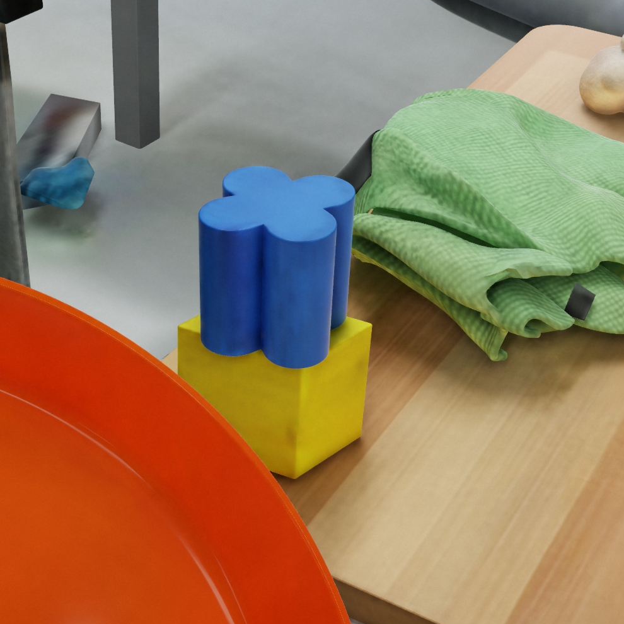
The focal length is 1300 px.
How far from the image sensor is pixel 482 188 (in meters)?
0.440

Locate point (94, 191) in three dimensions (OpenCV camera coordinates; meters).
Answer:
(-0.273, -0.151, 1.628)

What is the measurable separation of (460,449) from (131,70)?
1.357 m

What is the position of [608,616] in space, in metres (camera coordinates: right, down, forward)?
(0.076, 0.078, 0.334)

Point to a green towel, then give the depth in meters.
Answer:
(498, 169), 0.447 meters

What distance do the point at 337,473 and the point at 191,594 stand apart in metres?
0.112

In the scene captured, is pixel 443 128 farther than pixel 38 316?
Yes

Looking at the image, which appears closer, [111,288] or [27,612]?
[27,612]

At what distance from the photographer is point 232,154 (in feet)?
5.669

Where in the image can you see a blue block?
(271, 261)

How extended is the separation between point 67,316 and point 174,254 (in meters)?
1.267

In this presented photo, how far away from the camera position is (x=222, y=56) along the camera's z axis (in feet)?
6.498

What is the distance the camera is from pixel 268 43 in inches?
79.95

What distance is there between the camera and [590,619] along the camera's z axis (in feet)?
1.093

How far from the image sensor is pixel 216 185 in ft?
5.441

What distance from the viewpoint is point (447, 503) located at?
36.6 cm

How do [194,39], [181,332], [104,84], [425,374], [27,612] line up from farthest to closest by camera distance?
1. [194,39]
2. [104,84]
3. [425,374]
4. [181,332]
5. [27,612]

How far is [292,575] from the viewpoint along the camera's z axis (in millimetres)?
269

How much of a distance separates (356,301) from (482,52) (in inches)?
65.88
